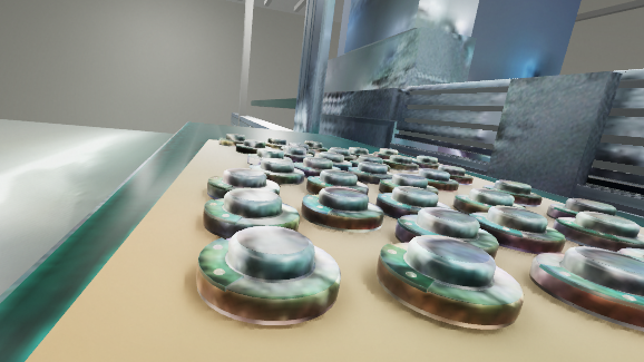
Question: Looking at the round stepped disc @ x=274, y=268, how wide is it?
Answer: Approximately 1.2 inches.

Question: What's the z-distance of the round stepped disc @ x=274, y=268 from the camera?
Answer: Approximately 2.6 inches.

